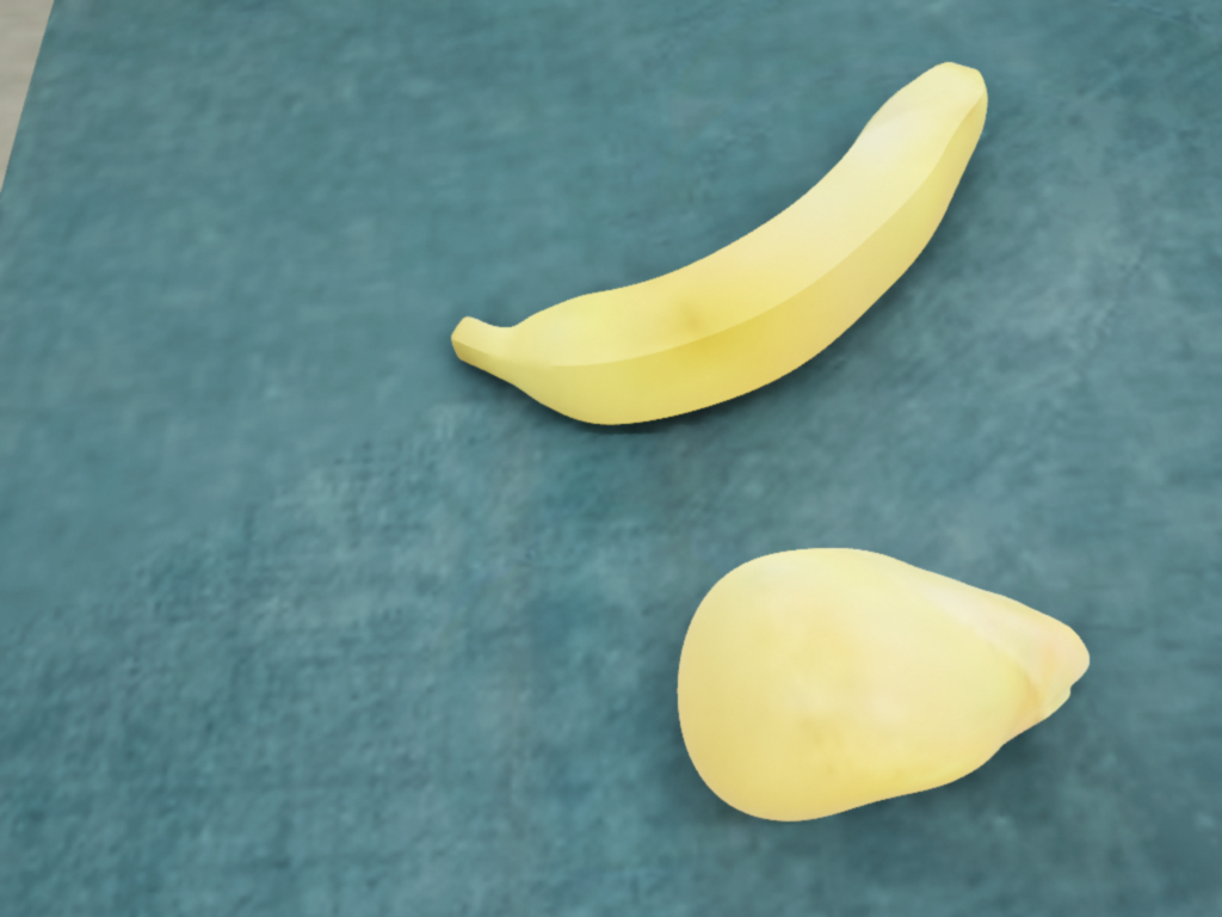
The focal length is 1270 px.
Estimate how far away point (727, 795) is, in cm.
25.2
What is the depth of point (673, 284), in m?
0.323
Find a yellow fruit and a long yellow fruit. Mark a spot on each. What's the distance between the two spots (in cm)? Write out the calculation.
Yellow fruit: pixel (778, 641), depth ≈ 24.0 cm
Long yellow fruit: pixel (770, 328), depth ≈ 32.2 cm
Difference across the image ≈ 6.8 cm
Depth difference = 32.2 - 24.0 = 8.2 cm
Total distance = √(difference across the image² + depth difference²) = √(6.8² + 8.2²) = 10.7 cm
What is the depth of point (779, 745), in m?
0.235
